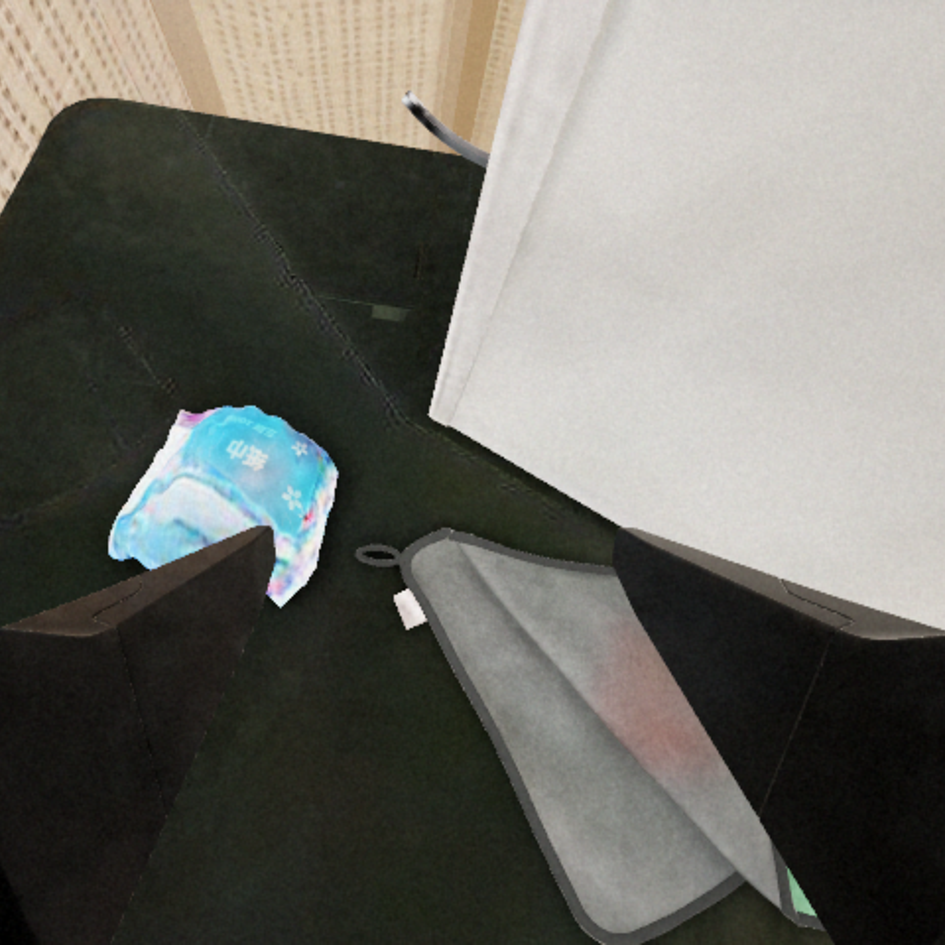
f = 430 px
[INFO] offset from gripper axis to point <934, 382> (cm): 14.4 to the right / 3.8 up
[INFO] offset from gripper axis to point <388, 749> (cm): 2.3 to the left / 21.9 down
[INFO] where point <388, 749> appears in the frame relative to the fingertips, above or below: below
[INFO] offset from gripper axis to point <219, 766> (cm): 13.4 to the left / 22.0 down
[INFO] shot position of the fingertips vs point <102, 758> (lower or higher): higher
